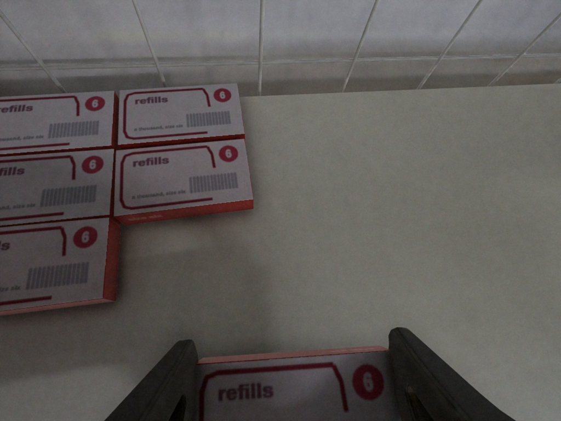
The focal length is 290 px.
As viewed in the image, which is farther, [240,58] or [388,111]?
[240,58]

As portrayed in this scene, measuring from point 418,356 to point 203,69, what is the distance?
0.238 m

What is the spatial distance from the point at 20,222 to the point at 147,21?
146mm

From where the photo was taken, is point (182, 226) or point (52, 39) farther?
point (52, 39)

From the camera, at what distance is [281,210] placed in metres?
0.159

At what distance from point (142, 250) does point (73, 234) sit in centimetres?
2.9

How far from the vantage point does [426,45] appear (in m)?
0.242

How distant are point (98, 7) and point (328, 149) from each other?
167 mm

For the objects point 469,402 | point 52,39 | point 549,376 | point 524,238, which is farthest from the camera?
point 52,39

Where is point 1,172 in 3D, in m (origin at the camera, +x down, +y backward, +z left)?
(-0.018, -0.138, 0.132)

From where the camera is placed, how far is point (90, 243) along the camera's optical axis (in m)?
0.130

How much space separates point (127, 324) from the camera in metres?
0.131

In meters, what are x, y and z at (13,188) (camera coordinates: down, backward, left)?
(-0.010, -0.136, 0.124)

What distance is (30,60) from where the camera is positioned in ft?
0.673

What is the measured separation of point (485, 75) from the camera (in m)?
0.285

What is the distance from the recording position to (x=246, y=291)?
14.1 centimetres

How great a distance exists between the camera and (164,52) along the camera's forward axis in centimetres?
21.4

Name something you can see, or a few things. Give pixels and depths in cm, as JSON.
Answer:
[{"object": "staple box", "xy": [45, 276], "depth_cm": 12.3}]
